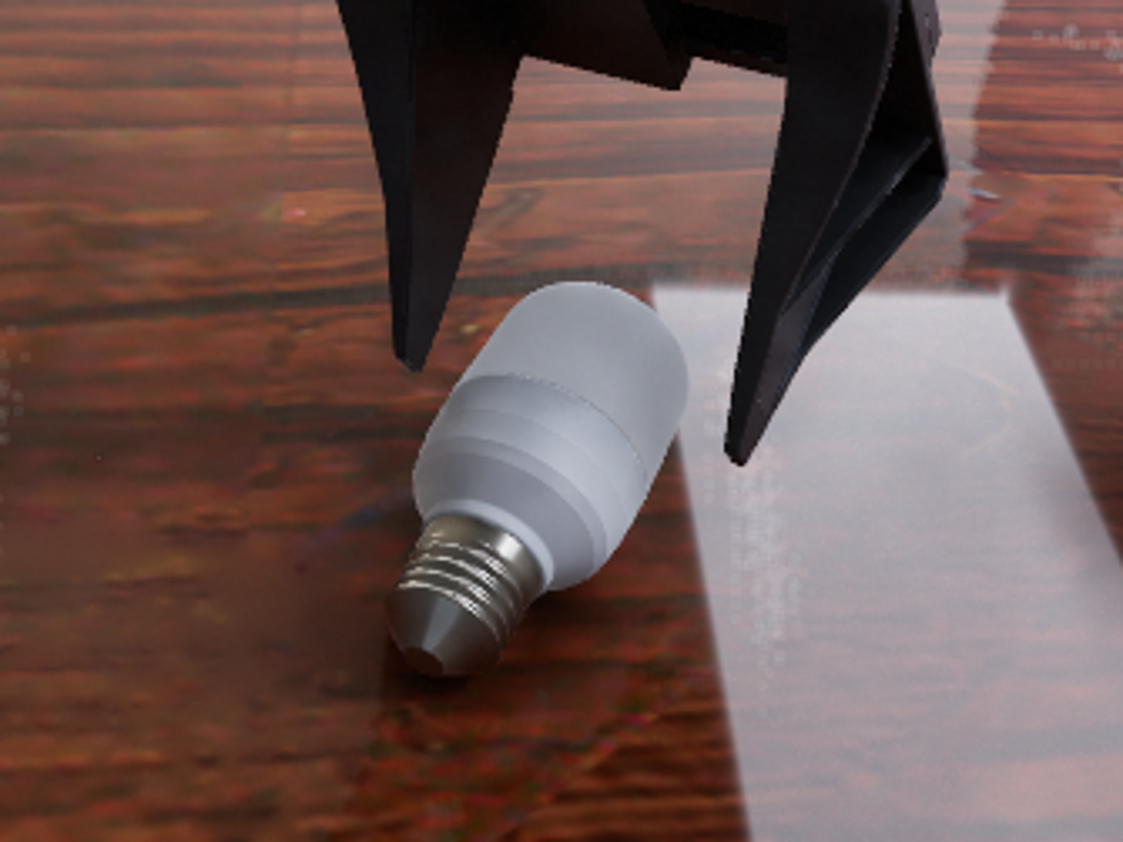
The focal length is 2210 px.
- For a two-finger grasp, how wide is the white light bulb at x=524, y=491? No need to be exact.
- Roughly 0.05 m.
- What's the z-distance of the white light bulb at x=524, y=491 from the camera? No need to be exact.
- Roughly 0.45 m.
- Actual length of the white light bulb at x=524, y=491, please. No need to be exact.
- Roughly 0.09 m.
